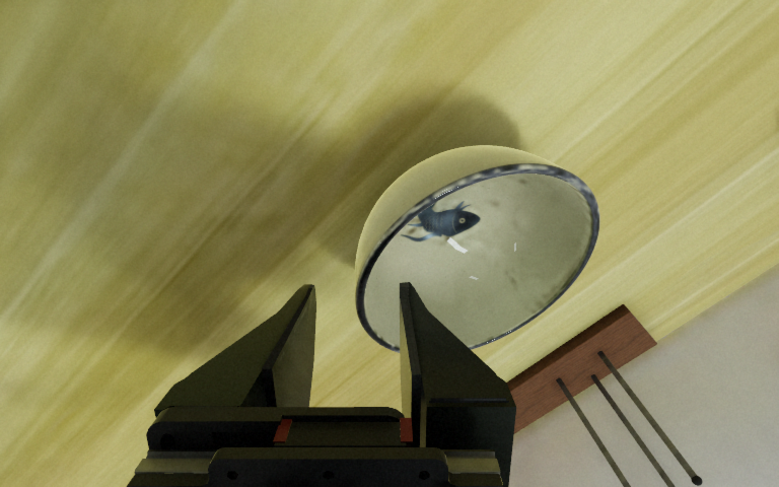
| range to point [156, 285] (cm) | 22.2 |
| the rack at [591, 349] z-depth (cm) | 40.0 |
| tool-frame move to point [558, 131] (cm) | 10.3 to the right, 7.0 up, 7.1 forward |
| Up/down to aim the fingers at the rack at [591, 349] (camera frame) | down |
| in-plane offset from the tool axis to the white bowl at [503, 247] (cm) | 7.6 to the right, 0.9 up |
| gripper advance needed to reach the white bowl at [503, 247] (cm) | 6.1 |
